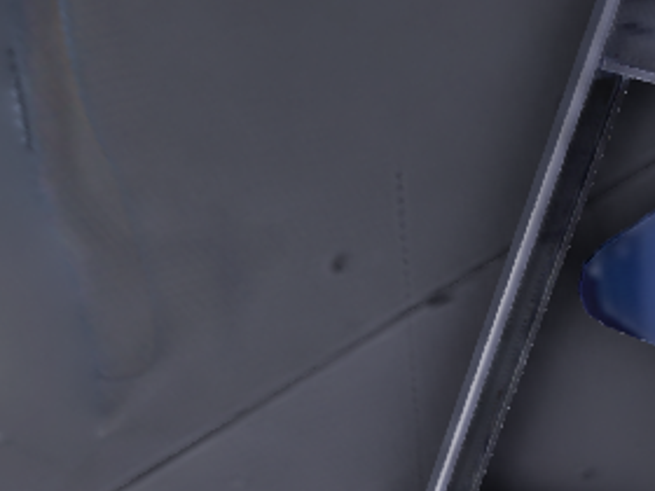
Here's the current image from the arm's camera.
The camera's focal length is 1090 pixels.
**Question:** Find out if point 433,407 is farther than 7 cm from the camera
**Answer:** yes

**Question:** Estimate the camera's range to point 256,272. (in cm)
**Answer:** 14.2 cm

**Question:** Taking depth into account, what's the distance between point 221,1 and point 256,272, in cm?
**Answer:** 3.5 cm

**Question:** What's the depth of point 333,157 in this frame, in cm?
**Answer:** 13.6 cm

**Question:** So how far away from us is point 94,195 in this picture, in cm?
**Answer:** 13.9 cm

**Question:** Depth of point 422,288 from the viewer, in cm?
**Answer:** 14.2 cm

**Question:** Let me know the depth of point 92,305. (in cm)
**Answer:** 14.5 cm

**Question:** How far is point 221,1 from where the picture was taken, in cm?
**Answer:** 13.0 cm

